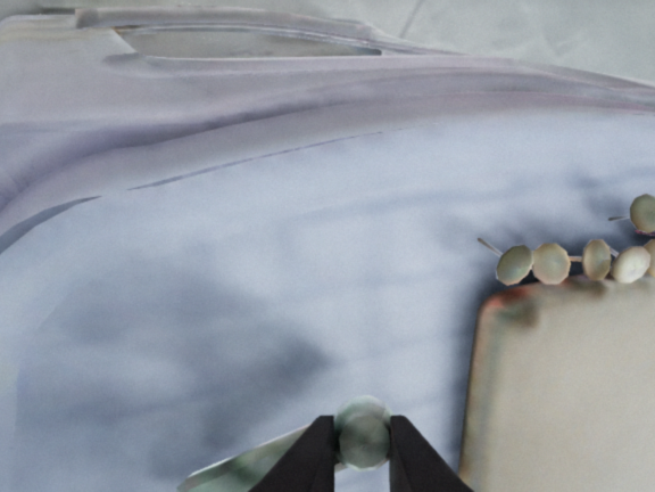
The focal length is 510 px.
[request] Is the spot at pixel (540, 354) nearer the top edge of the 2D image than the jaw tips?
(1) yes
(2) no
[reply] 1
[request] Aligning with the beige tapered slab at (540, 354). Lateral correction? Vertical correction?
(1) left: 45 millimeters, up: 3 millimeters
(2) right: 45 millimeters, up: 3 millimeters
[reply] 2
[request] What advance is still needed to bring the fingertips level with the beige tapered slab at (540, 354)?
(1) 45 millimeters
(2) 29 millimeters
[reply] 2
